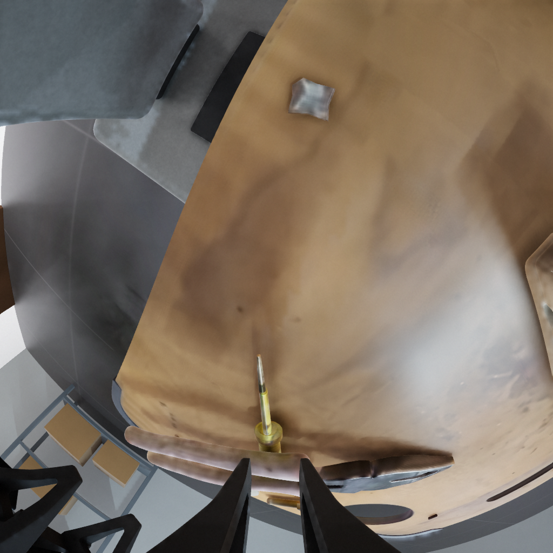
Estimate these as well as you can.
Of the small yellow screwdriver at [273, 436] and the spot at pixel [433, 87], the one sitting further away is the small yellow screwdriver at [273, 436].
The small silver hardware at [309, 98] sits seven centimetres from the camera.
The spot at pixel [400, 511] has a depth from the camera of one hundred fourteen centimetres.
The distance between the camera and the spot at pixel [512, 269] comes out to seven centimetres.
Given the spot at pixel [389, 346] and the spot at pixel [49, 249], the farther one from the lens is the spot at pixel [49, 249].
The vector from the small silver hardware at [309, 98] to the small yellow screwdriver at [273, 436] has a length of fifteen centimetres.
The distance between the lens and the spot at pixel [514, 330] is eight centimetres.
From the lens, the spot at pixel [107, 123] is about forty-four centimetres away.
